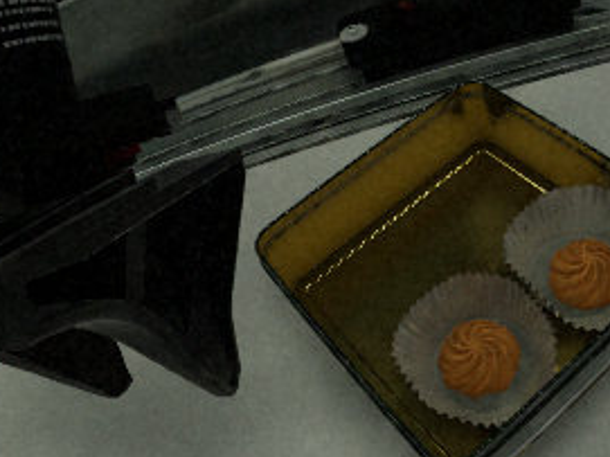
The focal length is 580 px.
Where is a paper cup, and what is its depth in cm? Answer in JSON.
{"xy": [440, 309], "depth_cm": 30.0}
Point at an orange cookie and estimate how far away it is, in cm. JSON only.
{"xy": [586, 275], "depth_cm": 28.6}
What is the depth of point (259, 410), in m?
0.31
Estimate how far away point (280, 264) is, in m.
0.34
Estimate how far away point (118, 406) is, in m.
0.34
